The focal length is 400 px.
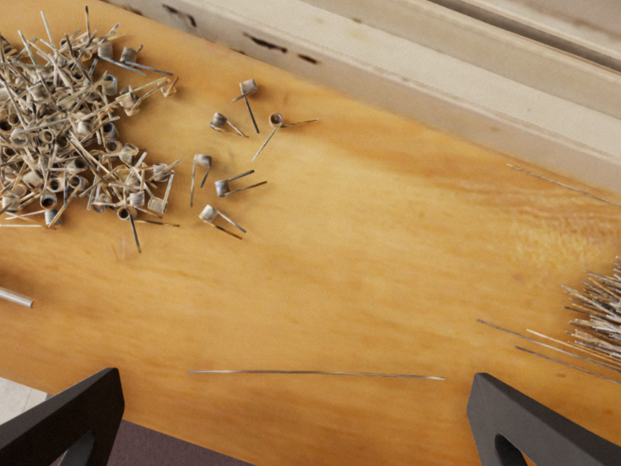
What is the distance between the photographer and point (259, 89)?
0.414 feet

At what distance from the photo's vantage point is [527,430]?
0.082m

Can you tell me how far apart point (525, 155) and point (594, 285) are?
48 mm

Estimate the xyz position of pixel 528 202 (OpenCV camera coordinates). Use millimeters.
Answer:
(70, -10, 129)

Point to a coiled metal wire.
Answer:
(19, 131)

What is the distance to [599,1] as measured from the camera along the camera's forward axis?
91 mm

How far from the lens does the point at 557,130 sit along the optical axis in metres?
0.128

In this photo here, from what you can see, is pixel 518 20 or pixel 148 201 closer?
pixel 518 20

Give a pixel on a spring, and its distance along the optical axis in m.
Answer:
(218, 118), 0.121 m

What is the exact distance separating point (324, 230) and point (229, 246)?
31 mm

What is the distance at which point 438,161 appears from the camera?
0.128 m

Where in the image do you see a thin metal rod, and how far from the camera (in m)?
(355,373), 0.124 m

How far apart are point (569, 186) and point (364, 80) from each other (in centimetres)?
7.5

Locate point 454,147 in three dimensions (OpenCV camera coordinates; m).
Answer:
(0.046, -0.027, 0.128)

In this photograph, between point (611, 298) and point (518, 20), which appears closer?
point (518, 20)

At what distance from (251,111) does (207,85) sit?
0.016 meters

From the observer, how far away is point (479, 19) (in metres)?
0.109

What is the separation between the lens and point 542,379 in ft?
0.420

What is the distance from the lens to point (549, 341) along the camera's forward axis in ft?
0.421
